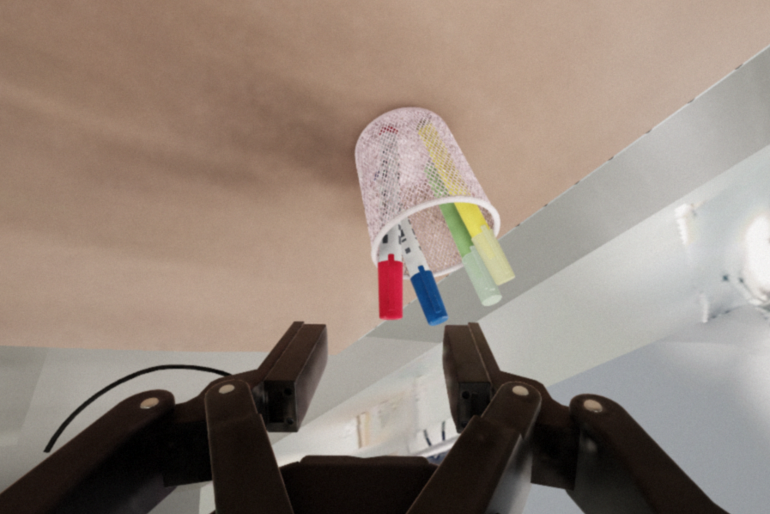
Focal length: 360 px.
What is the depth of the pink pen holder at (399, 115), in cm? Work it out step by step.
Physical size ≈ 12.6 cm
Edges: (369, 123), (455, 270)
Size in the image = √((455 − 369)² + (270 − 123)²) = 170 px
Distance = focal length × physical size ÷ size in the image = 360 × 12.6 ÷ 170 = 26.7 cm
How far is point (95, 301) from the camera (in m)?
0.36
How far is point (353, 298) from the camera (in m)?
0.48
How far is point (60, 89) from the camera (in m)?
0.20
